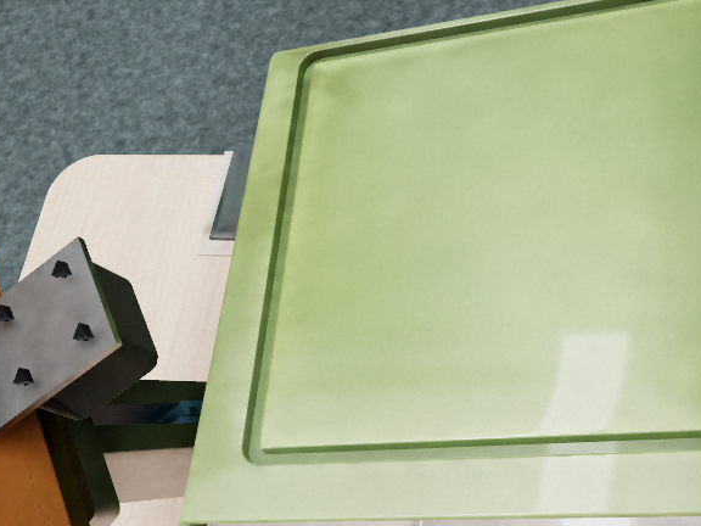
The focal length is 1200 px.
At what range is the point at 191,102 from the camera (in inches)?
51.76

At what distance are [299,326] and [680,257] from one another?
78mm

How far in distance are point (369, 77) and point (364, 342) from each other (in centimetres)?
7.1

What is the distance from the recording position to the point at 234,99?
1.301 metres

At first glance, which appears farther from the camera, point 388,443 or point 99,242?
point 99,242

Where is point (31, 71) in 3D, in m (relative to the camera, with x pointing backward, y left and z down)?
(-1.402, 0.376, -0.225)

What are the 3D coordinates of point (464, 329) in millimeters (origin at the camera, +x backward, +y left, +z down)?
(-237, -22, 13)

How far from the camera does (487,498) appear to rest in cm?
21.7

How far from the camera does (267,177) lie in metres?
0.277

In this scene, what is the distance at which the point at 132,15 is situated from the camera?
140.1 cm

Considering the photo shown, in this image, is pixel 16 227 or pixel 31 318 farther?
pixel 16 227

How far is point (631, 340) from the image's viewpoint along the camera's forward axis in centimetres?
22.3

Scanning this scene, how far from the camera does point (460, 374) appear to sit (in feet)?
0.760

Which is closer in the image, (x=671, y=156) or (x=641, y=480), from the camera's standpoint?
(x=641, y=480)

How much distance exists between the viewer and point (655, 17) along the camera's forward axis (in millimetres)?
260

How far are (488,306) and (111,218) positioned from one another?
27.6cm

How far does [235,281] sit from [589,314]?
79mm

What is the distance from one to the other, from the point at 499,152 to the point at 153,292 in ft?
0.766

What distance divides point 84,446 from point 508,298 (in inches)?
3.74

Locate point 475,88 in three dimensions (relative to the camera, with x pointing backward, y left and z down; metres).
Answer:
(-0.268, -0.028, -0.039)

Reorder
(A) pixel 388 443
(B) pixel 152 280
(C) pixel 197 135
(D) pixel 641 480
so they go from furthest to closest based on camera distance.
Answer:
(C) pixel 197 135, (B) pixel 152 280, (A) pixel 388 443, (D) pixel 641 480

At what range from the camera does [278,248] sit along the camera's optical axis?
26.8 centimetres

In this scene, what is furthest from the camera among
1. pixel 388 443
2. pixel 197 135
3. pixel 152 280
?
pixel 197 135
